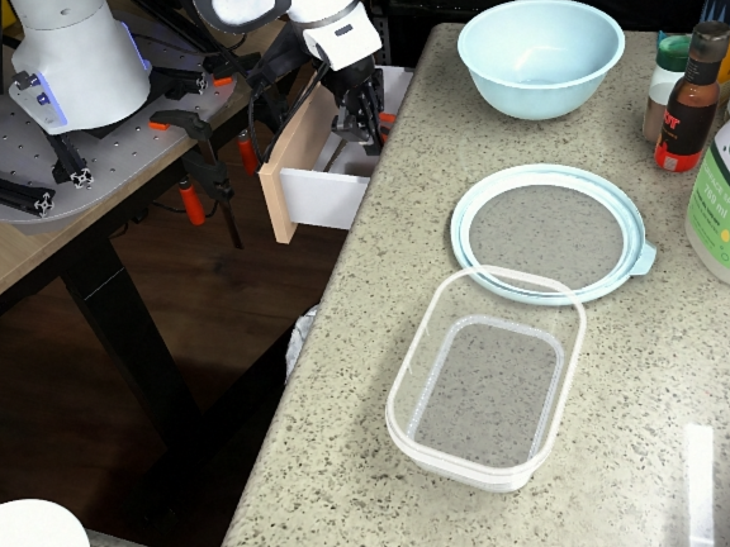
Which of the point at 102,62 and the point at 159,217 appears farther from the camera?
the point at 159,217

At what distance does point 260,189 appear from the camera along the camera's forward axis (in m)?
2.148

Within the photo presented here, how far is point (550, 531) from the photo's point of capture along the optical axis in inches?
21.41

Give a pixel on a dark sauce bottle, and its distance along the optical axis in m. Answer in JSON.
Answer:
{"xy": [685, 123], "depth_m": 0.731}

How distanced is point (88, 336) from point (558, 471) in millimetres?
1537

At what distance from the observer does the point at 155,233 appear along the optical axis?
2071 millimetres

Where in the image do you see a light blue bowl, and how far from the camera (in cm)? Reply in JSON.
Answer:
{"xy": [540, 48], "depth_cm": 91.2}

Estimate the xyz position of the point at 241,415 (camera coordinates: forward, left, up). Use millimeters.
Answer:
(1559, 268, -310)

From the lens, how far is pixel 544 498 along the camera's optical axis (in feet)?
1.841

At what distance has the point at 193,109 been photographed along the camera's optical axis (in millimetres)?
1040

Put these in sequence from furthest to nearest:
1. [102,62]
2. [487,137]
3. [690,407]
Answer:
[102,62], [487,137], [690,407]

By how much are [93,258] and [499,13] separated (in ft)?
2.127

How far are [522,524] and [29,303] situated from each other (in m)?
1.736

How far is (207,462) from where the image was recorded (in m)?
1.521

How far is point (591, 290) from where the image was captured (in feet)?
2.223

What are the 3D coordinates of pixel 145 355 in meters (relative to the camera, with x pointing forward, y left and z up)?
(1.215, 0.373, -0.139)

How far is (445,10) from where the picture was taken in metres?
1.014

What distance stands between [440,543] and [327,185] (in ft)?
1.654

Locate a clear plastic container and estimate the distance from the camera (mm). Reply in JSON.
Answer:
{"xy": [469, 366], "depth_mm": 642}

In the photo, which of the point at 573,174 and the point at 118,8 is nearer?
the point at 573,174
